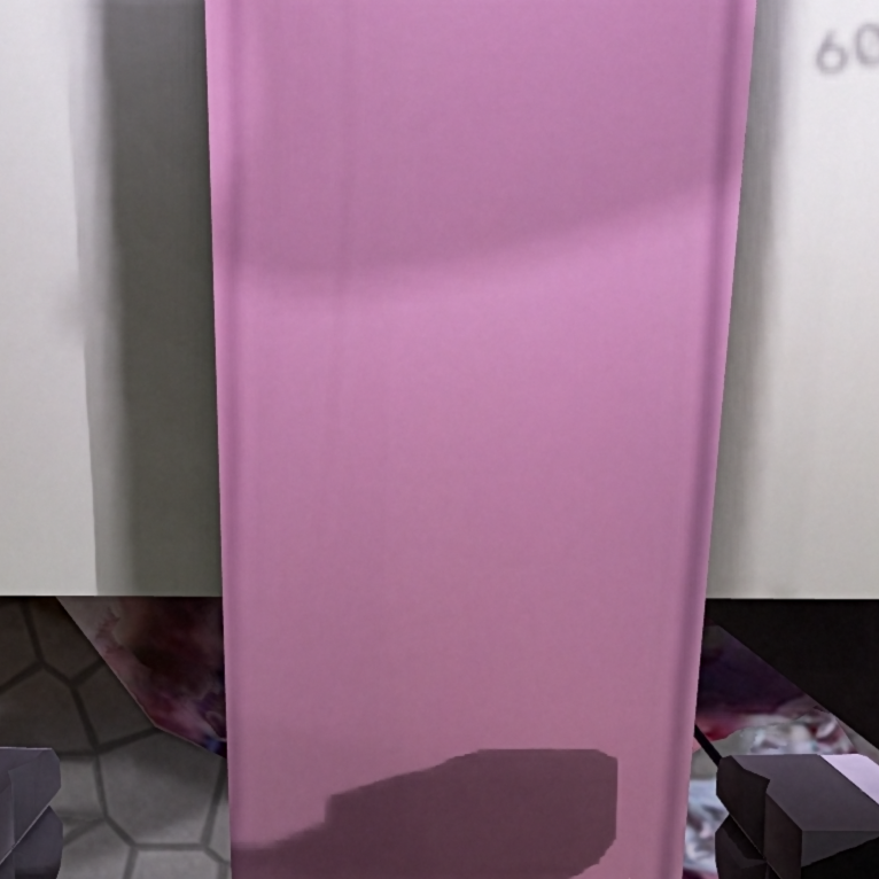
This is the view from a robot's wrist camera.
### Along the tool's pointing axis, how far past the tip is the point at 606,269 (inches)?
0.5 inches

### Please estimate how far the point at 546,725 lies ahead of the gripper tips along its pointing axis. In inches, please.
0.5 inches

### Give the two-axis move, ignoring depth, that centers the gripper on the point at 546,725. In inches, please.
0.9 inches right, 0.1 inches up

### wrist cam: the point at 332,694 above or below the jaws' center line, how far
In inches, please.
0.3 inches up

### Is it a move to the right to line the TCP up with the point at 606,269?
yes

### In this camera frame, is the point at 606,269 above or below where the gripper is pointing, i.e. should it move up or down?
up

